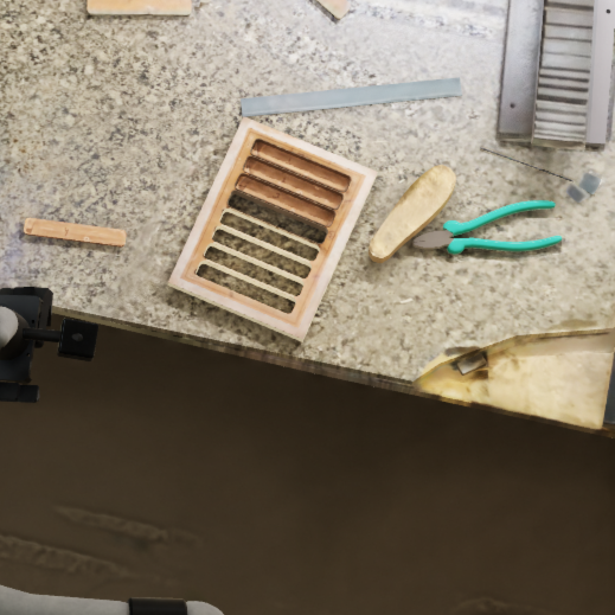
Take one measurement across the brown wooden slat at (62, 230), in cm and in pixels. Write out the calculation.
Real span ≈ 12.4 cm
Opposite edges: (25, 226), (125, 238)
Span in the image = sqrt((125 - 25)^2 + (238 - 226)^2) = 101 px
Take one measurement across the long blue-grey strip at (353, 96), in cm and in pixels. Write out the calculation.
Real span ≈ 27.2 cm
Opposite edges: (241, 108), (460, 86)
Span in the image = sqrt((460 - 241)^2 + (108 - 86)^2) = 220 px
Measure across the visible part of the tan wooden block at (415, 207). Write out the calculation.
Real span ≈ 14.8 cm
Opposite edges: (368, 255), (452, 171)
Span in the image = sqrt((452 - 368)^2 + (255 - 171)^2) = 119 px
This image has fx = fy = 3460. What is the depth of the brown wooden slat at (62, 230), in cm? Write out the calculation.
Distance = focal length * real span / span in the image = 3460 * 12.4 / 101 = 424.8 cm
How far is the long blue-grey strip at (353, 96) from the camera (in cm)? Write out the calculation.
Distance = focal length * real span / span in the image = 3460 * 27.2 / 220 = 427.8 cm
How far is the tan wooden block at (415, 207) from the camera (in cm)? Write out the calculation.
Distance = focal length * real span / span in the image = 3460 * 14.8 / 119 = 430.3 cm
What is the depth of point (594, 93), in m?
4.25
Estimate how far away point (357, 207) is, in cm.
422.0
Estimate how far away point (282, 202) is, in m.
4.23
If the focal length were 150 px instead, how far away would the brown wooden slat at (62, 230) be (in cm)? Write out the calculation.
Distance = focal length * real span / span in the image = 150 * 12.4 / 101 = 18.4 cm
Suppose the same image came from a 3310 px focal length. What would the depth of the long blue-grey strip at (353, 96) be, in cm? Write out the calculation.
Distance = focal length * real span / span in the image = 3310 * 27.2 / 220 = 409.2 cm
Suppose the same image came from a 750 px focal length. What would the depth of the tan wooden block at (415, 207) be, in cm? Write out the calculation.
Distance = focal length * real span / span in the image = 750 * 14.8 / 119 = 93.3 cm
